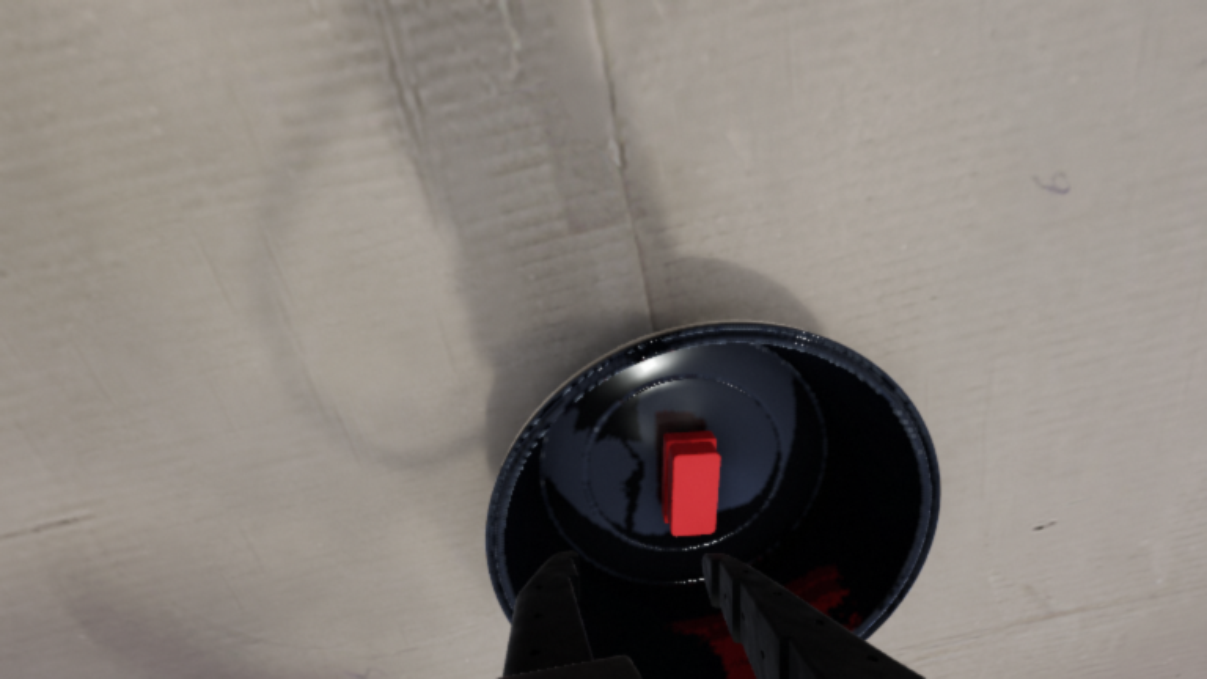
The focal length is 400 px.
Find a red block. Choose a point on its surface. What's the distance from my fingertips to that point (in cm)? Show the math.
Where the fingertips would meet: pixel (642, 560), depth ≈ 10.9 cm
Red block: pixel (690, 517), depth ≈ 15.3 cm
Ahead = object depth - fingertip depth = 15.3 - 10.9 = 4.4 cm
Right of the fingertips ≈ 2.2 cm
Down from the fingertips ≈ 0.8 cm
Total distance = sqrt(ahead^2 + right^2 + down^2) = sqrt(4.4^2 + 2.2^2 + 0.8^2) = 5.0 cm
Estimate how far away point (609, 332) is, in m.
0.15
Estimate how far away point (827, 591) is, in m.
0.15
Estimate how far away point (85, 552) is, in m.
0.16
